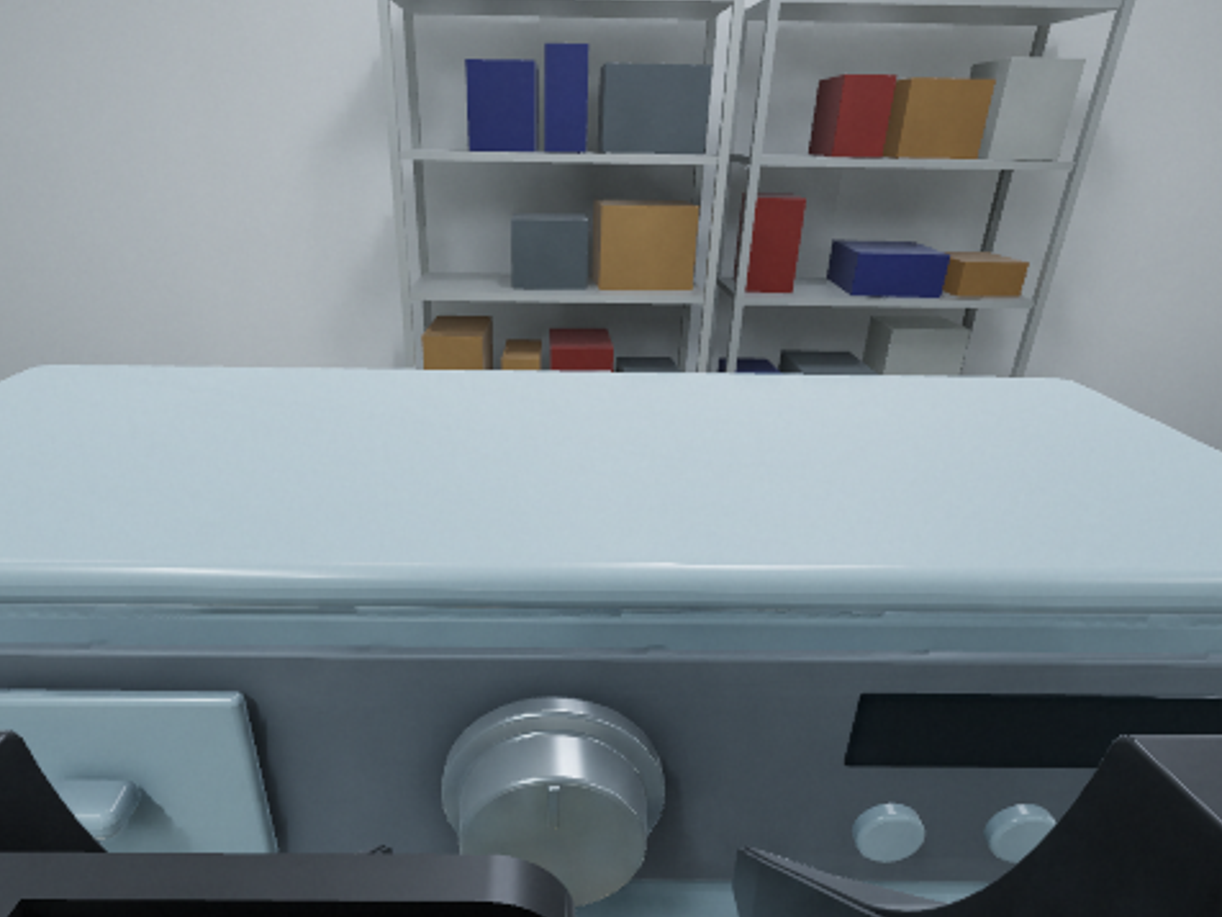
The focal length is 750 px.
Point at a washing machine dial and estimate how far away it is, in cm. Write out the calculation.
Position in the image: (586, 830)
Opposite edges: (453, 745), (649, 832)
Apparent size = √((649 − 453)² + (832 − 745)²) = 214 px
Actual size ≈ 4.4 cm
Distance from the camera = focal length × actual size / apparent size = 750 × 4.4 / 214 = 15.4 cm
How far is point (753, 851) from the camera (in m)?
0.14
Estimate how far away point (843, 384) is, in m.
0.26
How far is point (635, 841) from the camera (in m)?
0.15
